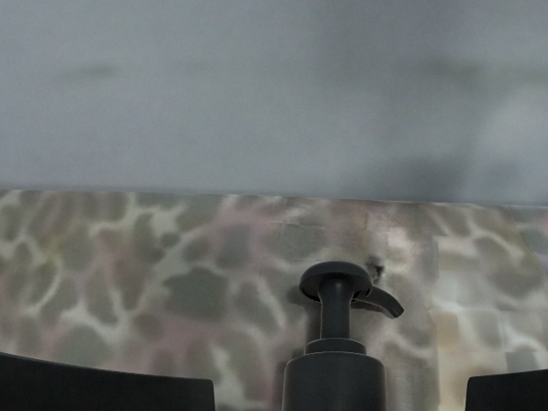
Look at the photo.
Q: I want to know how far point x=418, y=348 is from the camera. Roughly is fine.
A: 15 centimeters
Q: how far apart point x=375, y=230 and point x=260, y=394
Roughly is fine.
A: 8 centimeters
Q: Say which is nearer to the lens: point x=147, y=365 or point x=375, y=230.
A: point x=147, y=365
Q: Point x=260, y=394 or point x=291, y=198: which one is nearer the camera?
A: point x=260, y=394
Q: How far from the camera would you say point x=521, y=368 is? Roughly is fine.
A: 14 centimeters
